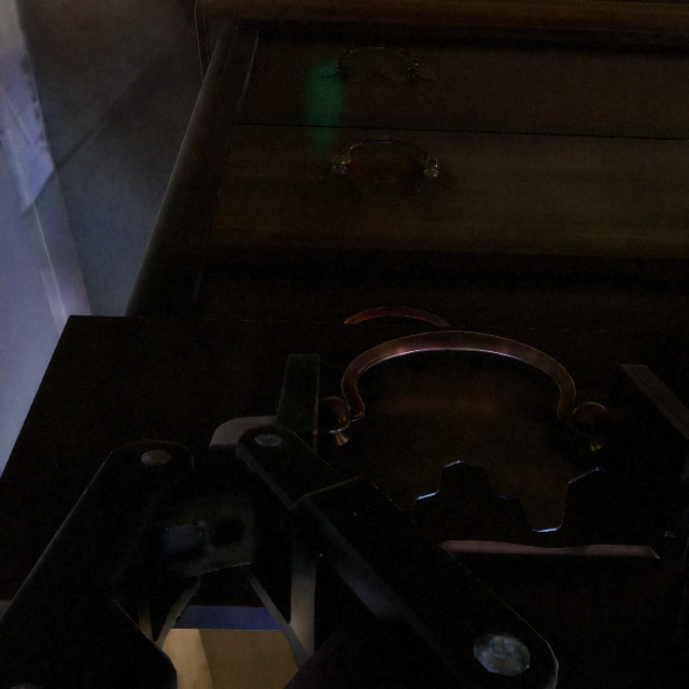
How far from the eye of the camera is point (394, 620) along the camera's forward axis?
82 millimetres

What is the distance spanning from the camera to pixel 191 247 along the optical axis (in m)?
0.409

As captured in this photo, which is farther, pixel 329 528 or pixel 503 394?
pixel 503 394

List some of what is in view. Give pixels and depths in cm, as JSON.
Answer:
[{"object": "wooden furniture", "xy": [339, 201], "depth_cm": 44.9}]

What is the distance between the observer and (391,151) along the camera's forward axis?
1.631 feet

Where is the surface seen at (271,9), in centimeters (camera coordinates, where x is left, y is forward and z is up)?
(6.8, 66.3, 31.6)

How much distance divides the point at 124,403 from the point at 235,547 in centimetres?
7.1

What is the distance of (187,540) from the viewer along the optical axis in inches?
4.67

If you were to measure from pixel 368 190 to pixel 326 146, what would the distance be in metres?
0.061

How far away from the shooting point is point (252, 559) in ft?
0.402

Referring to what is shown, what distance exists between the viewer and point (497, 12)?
2.184 ft

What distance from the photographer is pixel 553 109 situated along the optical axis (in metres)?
0.564

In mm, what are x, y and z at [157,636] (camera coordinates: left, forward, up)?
(29, 109, -45)

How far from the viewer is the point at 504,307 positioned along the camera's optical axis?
390 mm

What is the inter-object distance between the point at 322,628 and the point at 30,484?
0.088 metres

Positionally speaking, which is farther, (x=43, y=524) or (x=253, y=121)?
(x=253, y=121)

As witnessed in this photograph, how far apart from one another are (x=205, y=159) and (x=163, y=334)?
1.022 ft

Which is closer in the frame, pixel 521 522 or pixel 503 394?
pixel 521 522
